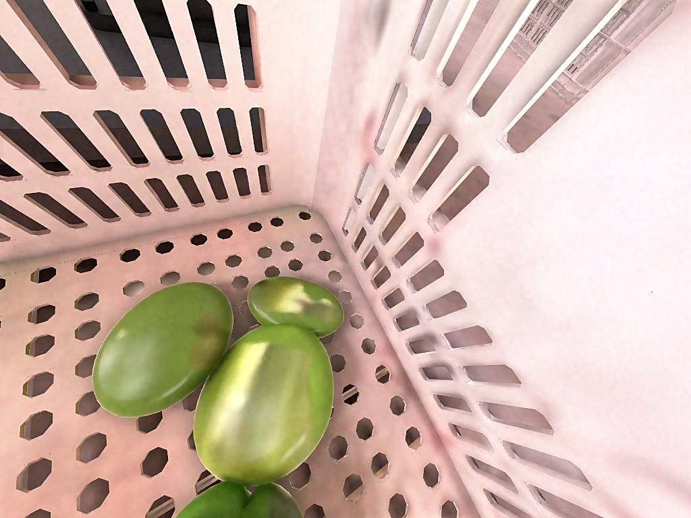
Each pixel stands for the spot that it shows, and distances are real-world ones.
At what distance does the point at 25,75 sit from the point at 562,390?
0.227 meters

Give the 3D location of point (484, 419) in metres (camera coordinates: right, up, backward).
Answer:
(0.065, -0.075, -0.102)

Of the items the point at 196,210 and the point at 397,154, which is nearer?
the point at 397,154

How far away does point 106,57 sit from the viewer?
0.083m

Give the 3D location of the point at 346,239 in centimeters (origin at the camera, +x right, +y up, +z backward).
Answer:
(0.1, 1.6, -17.7)

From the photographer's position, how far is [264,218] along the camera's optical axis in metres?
0.190

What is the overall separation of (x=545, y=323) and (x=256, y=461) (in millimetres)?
123

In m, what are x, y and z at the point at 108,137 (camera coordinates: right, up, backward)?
(-0.113, 0.057, -0.103)

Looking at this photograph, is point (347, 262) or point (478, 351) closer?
point (478, 351)

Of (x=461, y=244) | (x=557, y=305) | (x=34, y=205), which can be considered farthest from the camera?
(x=34, y=205)

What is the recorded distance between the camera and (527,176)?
0.197 feet

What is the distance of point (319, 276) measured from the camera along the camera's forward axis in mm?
176

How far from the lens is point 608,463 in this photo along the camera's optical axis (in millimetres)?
63

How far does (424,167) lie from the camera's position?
0.299 ft

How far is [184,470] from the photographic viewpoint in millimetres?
110

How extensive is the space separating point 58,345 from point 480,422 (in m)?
0.227

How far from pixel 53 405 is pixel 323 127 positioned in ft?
0.685

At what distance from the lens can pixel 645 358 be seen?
51 millimetres

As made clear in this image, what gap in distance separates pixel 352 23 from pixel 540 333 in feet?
0.467

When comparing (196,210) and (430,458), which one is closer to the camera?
(430,458)

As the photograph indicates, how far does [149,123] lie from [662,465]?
0.297 metres

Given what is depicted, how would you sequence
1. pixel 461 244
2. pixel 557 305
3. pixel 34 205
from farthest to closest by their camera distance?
pixel 34 205 > pixel 461 244 > pixel 557 305

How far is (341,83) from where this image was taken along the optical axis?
11.5 cm
